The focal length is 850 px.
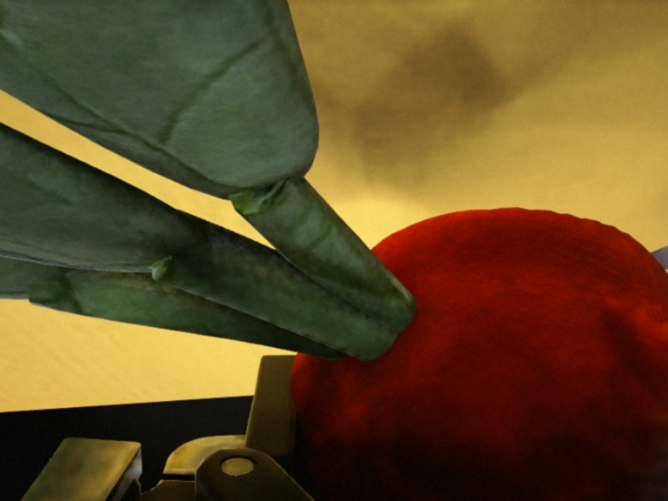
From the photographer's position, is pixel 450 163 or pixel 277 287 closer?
pixel 277 287

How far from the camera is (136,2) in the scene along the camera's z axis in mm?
73

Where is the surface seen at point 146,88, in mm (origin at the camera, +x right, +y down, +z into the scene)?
(-19, -16, 85)

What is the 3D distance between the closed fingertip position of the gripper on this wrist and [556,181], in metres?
0.126

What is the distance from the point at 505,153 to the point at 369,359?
0.150m

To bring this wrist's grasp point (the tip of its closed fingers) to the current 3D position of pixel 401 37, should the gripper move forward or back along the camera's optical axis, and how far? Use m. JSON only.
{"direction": "forward", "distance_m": 0.049}

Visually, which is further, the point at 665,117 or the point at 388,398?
the point at 665,117

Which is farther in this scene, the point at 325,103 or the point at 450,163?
the point at 450,163

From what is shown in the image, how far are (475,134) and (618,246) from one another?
0.117 m

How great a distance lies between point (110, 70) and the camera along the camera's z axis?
8.2 cm

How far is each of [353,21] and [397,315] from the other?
0.362 ft

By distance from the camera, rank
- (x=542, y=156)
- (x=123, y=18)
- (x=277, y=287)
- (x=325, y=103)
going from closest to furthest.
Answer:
(x=123, y=18) < (x=277, y=287) < (x=325, y=103) < (x=542, y=156)

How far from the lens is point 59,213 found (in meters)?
0.100

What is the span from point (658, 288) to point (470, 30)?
0.330 ft

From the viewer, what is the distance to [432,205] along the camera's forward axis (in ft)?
0.948

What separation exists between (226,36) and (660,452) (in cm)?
8.8

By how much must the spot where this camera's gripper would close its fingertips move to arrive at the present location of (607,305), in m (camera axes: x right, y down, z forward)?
(0.013, -0.019, -0.041)

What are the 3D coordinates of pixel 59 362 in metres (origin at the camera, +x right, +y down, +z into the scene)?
(-0.134, 0.055, 0.410)

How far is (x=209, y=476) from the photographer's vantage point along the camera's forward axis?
0.373 feet

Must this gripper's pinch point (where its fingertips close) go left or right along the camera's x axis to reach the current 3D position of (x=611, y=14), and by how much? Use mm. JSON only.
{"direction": "right", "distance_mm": 41}

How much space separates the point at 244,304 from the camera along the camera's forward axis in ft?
0.381

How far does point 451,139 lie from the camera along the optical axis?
0.843 ft

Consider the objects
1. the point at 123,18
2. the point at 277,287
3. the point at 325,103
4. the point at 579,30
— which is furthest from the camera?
the point at 325,103

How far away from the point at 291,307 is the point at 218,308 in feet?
0.070

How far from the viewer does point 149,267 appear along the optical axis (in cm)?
11.5

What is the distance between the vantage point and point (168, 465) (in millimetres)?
127

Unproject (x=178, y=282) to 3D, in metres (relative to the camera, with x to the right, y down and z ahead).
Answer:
(-0.021, 0.004, 0.112)
